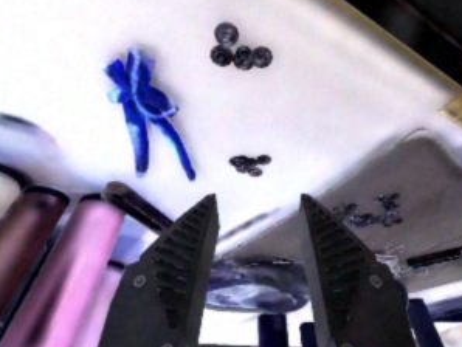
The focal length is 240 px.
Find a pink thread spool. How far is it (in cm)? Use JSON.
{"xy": [84, 248], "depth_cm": 16.0}
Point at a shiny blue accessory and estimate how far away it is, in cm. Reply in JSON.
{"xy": [124, 76], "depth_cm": 11.2}
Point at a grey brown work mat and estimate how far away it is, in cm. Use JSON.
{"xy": [439, 209], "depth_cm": 21.9}
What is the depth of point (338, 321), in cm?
8.4
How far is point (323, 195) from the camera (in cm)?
19.6
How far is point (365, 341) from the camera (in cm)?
7.8
